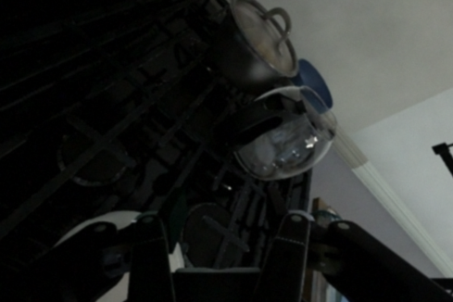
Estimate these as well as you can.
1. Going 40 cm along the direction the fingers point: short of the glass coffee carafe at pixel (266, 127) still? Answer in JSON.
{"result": false}
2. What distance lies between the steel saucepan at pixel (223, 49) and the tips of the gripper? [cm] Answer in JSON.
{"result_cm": 35.9}
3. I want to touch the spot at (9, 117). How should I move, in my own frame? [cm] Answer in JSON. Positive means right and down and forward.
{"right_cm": -26.2, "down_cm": -4.2, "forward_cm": 12.8}
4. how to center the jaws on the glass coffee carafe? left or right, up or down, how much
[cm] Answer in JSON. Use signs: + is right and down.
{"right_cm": 5.2, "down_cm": -2.2}
